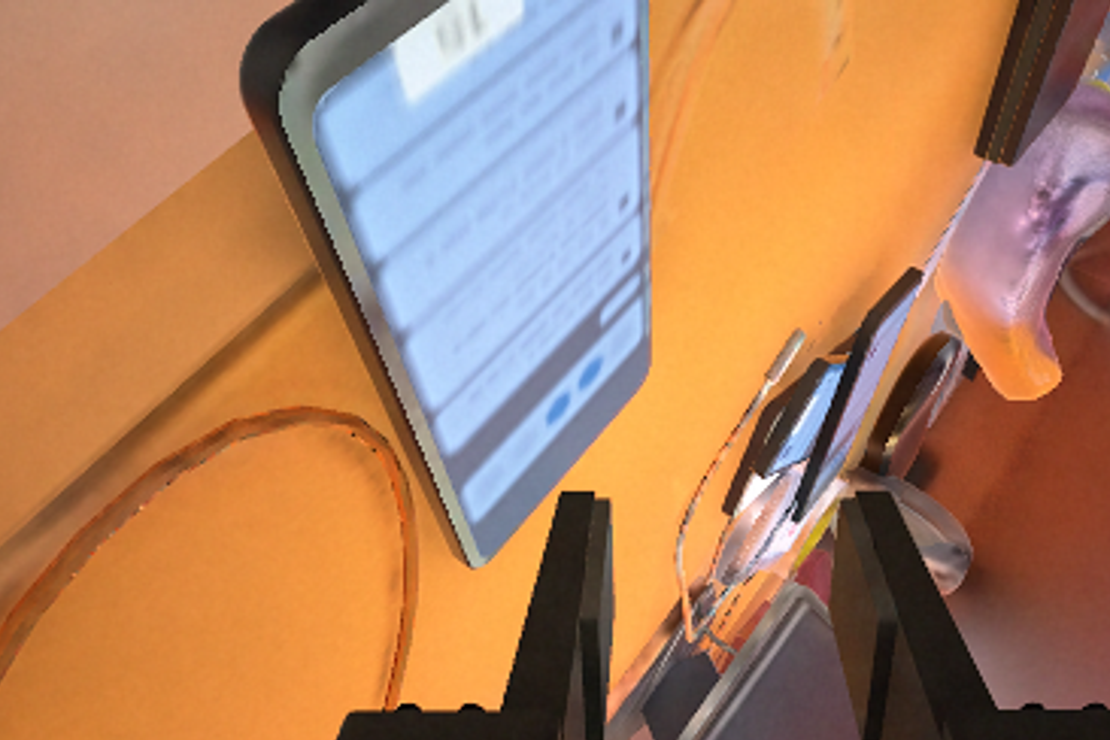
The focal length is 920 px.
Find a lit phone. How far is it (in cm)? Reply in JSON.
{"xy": [507, 283], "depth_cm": 18.7}
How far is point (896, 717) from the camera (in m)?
0.142
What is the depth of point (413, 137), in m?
0.142
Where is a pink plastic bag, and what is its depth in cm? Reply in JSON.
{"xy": [1059, 198], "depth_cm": 59.0}
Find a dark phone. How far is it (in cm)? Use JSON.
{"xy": [1075, 31], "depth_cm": 47.8}
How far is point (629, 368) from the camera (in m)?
0.267
